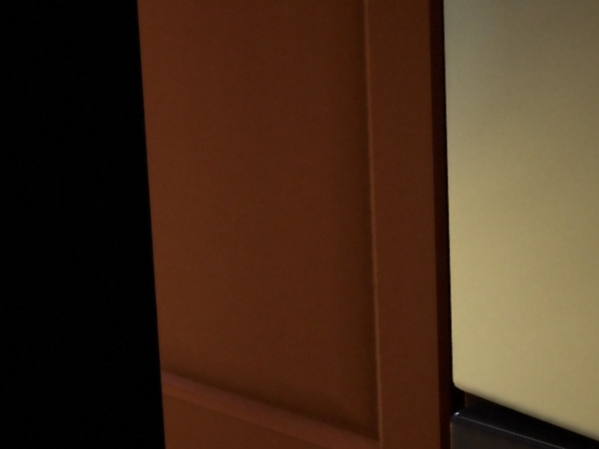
Check if the spot at 418,107 is closer to camera than the spot at 64,77. (Y/N)
=> N
Quick one: depth of the spot at 408,385?
=> 1.37 m
If you measured straight from the spot at 64,77 to the spot at 363,43 with a ruler, what would you get?
=> 0.66 m
How far from the spot at 418,107 is the spot at 153,103?
=> 0.19 m
From this vantage point, how far off is the spot at 363,43?
=> 1.34 m
Tell me how far into the scene the spot at 257,395 sits, measured from the camera.
=> 1.47 m
